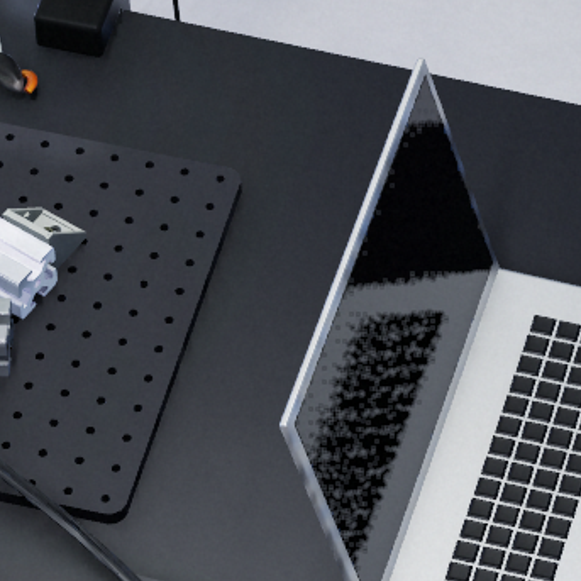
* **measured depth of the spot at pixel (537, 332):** 3.32 m
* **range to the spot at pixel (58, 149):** 3.43 m
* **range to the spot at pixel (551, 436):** 3.27 m
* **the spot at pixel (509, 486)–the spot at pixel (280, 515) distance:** 0.15 m
